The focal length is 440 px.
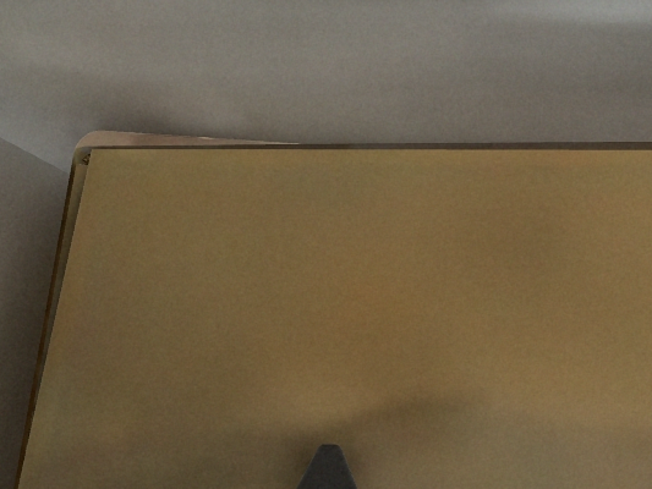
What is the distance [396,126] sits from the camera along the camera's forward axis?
0.33 m

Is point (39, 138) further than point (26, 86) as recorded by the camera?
Yes

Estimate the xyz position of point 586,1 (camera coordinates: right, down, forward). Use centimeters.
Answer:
(11.5, -10.7, 18.8)

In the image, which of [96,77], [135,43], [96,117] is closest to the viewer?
[135,43]

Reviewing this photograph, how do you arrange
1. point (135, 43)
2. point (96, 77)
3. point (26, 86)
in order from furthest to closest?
1. point (26, 86)
2. point (96, 77)
3. point (135, 43)

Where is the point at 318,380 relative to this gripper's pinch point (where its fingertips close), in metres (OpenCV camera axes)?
(-0.003, -0.016, 0.009)

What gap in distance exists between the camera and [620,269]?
112 mm

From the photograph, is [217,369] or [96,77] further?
[96,77]

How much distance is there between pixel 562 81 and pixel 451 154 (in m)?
0.18

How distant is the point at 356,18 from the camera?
0.21m

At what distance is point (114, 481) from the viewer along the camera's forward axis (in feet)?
0.33

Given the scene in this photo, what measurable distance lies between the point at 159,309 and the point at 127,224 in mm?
26

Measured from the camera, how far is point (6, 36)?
259mm

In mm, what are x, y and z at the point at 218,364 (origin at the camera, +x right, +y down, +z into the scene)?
(-26, 30, 109)

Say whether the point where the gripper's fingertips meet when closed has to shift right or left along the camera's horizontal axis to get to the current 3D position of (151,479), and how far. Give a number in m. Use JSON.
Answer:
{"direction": "left", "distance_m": 0.041}

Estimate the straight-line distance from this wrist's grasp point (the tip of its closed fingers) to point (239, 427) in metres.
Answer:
0.02

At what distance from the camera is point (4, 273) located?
1.470 feet

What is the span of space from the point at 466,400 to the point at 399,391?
0.02 metres

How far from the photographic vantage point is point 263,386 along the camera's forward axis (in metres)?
0.11

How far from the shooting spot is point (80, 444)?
4.05 inches

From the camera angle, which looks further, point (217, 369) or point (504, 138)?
point (504, 138)

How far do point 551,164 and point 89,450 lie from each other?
13.7cm

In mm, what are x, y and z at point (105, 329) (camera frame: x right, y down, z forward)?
(-55, 21, 111)

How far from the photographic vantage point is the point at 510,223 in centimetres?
11.6

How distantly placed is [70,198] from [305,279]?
0.233 ft
